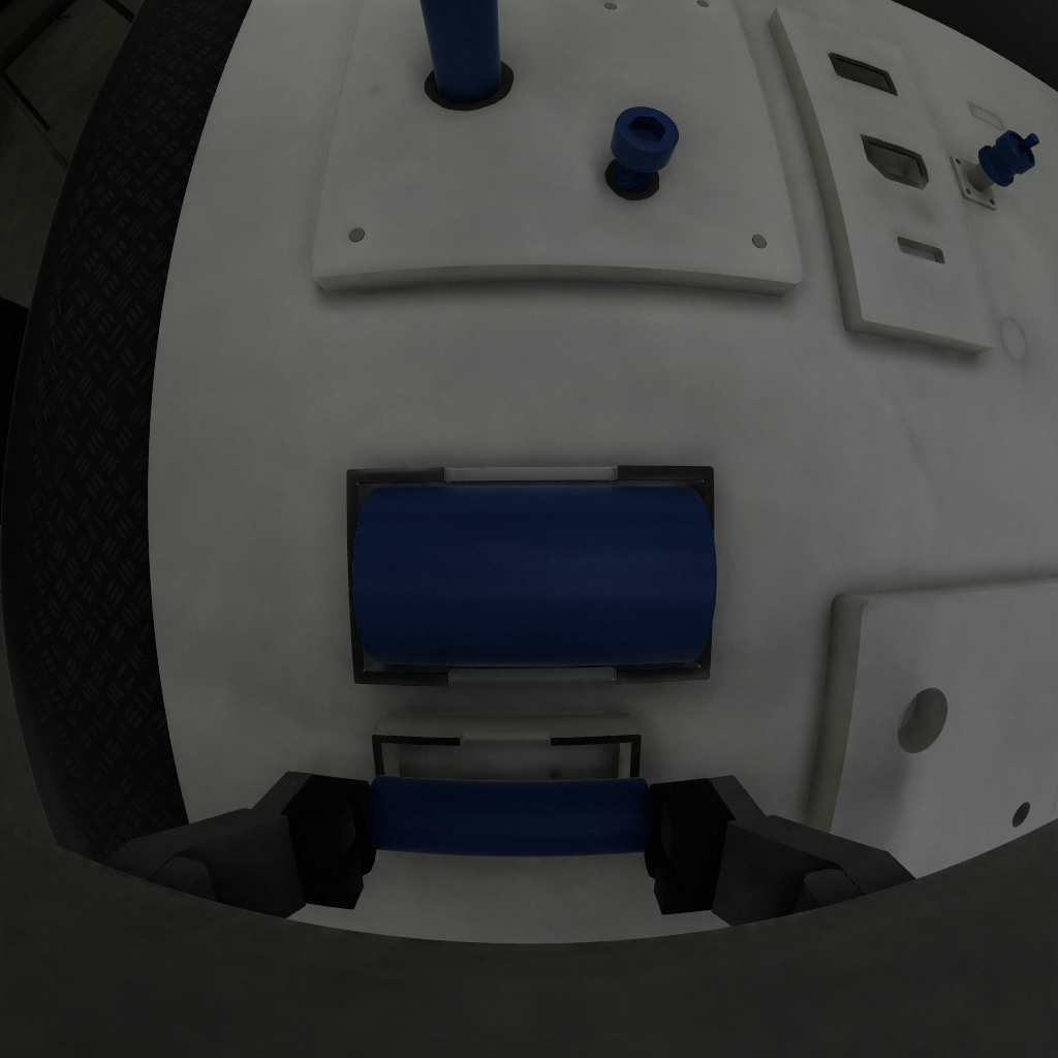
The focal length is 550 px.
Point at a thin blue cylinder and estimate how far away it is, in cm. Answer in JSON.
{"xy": [531, 816], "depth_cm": 8.3}
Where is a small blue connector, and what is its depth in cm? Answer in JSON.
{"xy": [1017, 158], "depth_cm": 8.7}
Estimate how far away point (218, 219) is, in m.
0.11
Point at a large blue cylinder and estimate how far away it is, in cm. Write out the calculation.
Position in the image: (429, 561)
Endpoints: (352, 576), (716, 576)
Apparent size = 716 - 352 = 364 px
True size ≈ 5.7 cm
Distance = focal length * true size / apparent size = 550 * 5.7 / 364 = 8.6 cm
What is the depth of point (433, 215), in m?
0.10
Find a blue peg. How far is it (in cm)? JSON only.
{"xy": [467, 66], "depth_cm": 9.0}
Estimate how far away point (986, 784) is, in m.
0.10
